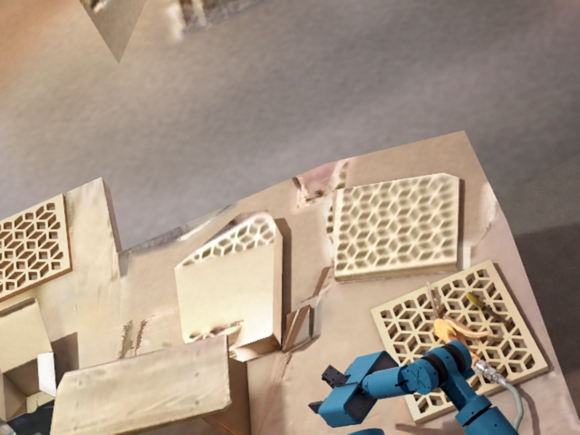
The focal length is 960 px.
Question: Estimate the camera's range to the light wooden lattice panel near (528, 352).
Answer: 1.89m

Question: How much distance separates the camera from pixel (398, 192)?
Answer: 2.28m

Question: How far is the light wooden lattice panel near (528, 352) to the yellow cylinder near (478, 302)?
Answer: 0.15m

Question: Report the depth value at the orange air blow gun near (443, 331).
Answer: 1.95m

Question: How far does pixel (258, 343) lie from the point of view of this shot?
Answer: 2.10m

